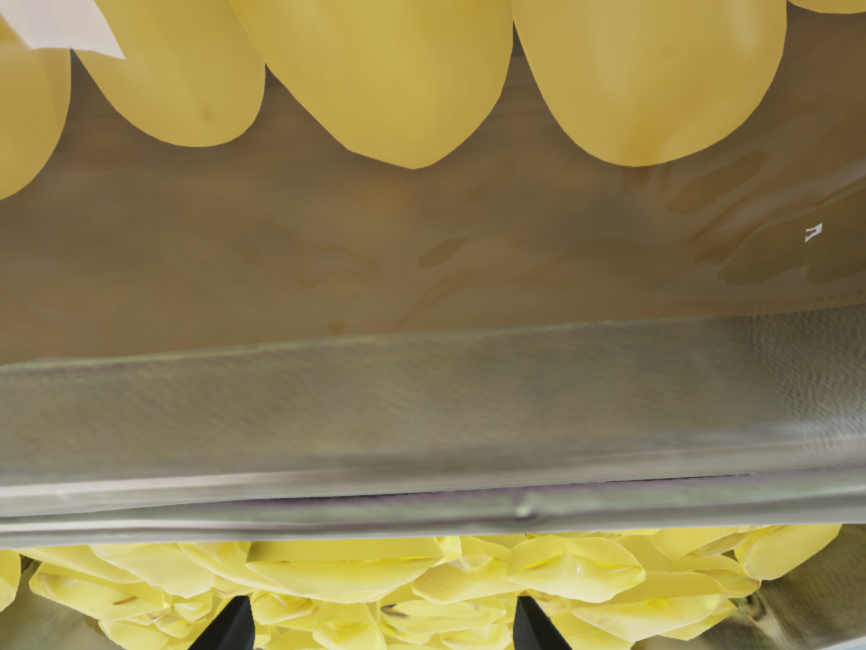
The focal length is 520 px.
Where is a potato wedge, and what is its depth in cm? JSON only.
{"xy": [572, 560], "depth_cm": 15.4}
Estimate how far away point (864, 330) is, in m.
0.082
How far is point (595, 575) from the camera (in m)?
0.157
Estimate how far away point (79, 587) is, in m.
0.167
